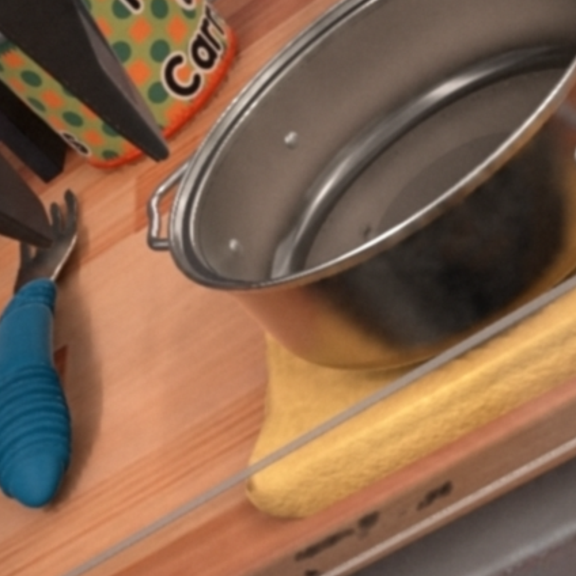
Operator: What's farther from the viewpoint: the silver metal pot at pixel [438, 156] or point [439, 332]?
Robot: the silver metal pot at pixel [438, 156]
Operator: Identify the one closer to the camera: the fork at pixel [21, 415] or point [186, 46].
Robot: the fork at pixel [21, 415]
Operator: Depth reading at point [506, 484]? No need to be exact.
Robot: 23 cm
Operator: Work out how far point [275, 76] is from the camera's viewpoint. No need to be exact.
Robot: 28 cm
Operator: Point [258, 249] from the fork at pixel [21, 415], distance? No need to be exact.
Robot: 8 cm
